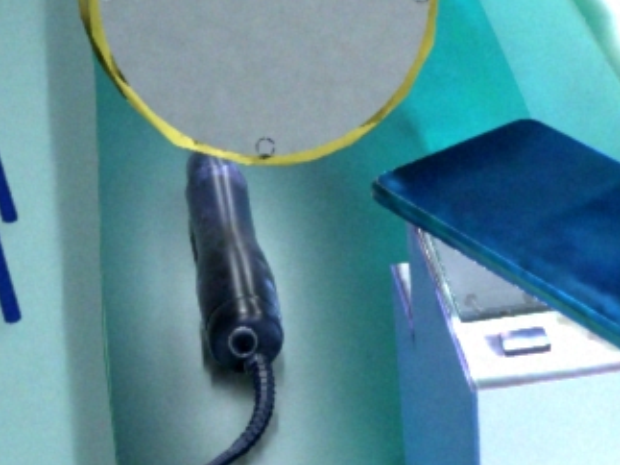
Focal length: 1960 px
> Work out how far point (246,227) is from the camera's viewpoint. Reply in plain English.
Close to 1005 mm.
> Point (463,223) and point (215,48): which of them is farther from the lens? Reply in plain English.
Probably point (463,223).
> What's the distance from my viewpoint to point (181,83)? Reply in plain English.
Looks like 415 mm.
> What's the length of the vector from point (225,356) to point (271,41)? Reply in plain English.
That's roughly 526 mm.
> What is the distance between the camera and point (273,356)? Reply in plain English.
It's roughly 935 mm from the lens.
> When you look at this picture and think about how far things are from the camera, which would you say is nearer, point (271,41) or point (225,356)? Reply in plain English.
It looks like point (271,41) is nearer.
